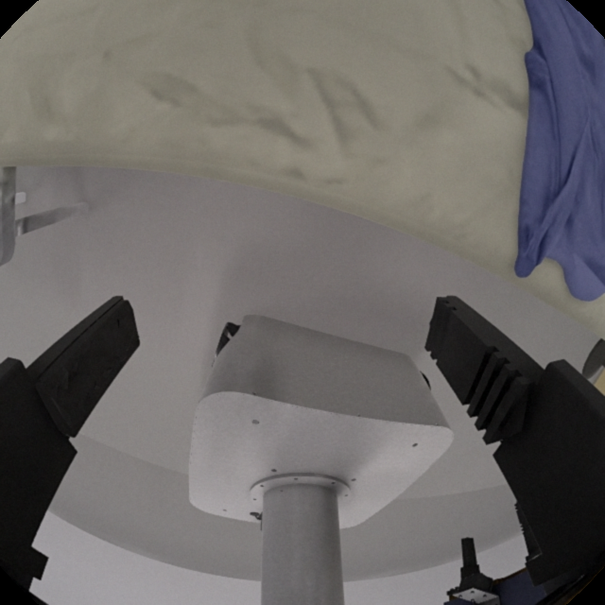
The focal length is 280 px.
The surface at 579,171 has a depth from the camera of 117 mm.
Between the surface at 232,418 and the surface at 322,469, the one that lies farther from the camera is the surface at 322,469.
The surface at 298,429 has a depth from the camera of 449 mm.
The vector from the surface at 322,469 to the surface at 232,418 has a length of 238 mm.
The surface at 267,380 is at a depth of 454 mm.
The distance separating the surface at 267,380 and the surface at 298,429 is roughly 105 mm.
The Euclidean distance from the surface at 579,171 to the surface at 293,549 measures 671 mm.
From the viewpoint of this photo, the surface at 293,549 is 379 mm away.
